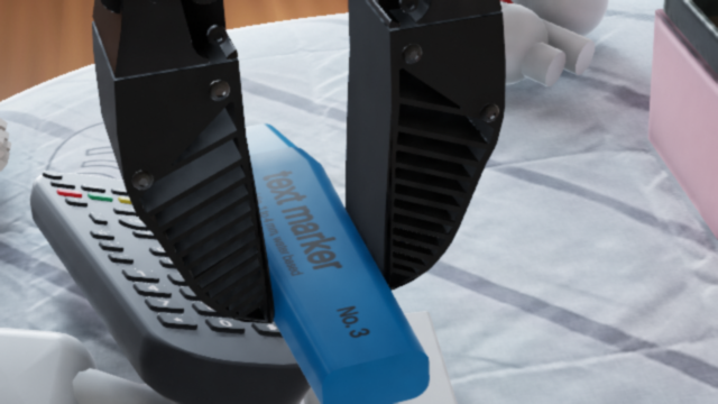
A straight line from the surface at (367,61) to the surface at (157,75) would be 4.7 centimetres long.
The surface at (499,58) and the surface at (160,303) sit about 12.5 centimetres from each other.
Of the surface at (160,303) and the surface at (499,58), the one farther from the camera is the surface at (160,303).
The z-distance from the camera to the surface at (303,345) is 26.7 centimetres.
